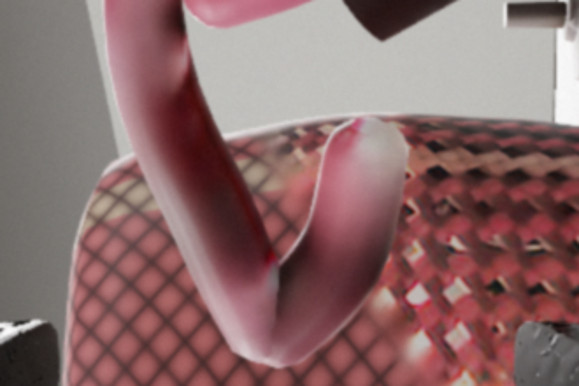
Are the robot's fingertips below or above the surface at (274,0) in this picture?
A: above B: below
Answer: B
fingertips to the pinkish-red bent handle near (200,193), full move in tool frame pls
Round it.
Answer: 0.02 m to the left, then 0.02 m up, then 0.03 m forward
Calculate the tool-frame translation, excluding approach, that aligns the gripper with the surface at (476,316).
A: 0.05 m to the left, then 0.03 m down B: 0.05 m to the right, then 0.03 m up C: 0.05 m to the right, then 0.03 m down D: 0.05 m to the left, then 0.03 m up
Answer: C
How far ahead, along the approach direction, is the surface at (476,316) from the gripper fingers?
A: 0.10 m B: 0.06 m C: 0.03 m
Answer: A
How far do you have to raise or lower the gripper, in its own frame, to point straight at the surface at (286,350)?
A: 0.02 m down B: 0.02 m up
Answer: A
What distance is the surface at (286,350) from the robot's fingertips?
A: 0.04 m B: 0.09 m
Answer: A
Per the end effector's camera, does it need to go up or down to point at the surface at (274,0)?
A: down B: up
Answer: B
